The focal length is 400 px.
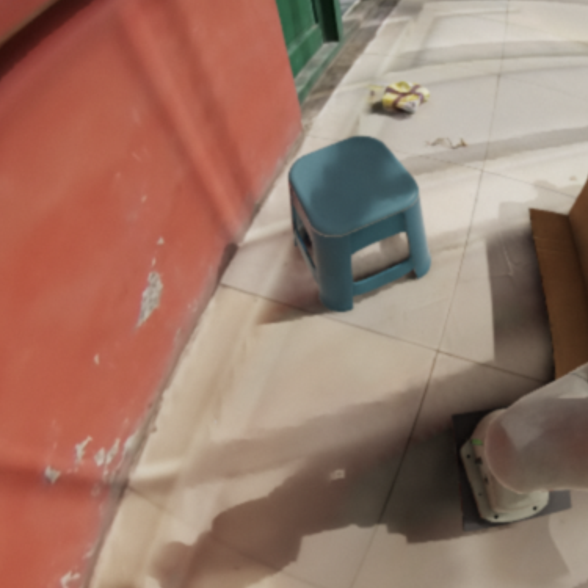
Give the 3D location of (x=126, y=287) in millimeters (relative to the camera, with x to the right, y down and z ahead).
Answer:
(-342, -13, 758)

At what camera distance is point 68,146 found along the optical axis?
0.53 metres

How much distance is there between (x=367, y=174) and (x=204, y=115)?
0.39m

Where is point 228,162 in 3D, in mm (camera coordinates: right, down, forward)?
(-170, -330, 953)

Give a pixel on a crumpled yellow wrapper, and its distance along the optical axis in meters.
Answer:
[400, 94], 1.225 meters

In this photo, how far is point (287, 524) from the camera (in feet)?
2.51

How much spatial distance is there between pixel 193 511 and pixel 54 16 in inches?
39.53

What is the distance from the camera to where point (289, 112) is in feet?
3.76

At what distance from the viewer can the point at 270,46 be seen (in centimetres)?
92.5

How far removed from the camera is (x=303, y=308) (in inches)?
39.10

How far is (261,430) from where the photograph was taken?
87.6 centimetres

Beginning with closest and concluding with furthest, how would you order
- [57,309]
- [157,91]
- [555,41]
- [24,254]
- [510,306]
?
1. [24,254]
2. [57,309]
3. [157,91]
4. [510,306]
5. [555,41]

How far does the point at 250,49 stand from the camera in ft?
2.81

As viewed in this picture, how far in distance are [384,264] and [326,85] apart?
86.1 cm

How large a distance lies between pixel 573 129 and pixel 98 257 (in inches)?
59.34

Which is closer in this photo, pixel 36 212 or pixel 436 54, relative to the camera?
pixel 36 212

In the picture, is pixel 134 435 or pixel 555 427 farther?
pixel 134 435

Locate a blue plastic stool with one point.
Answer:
(356,204)

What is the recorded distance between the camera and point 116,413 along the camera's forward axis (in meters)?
0.81
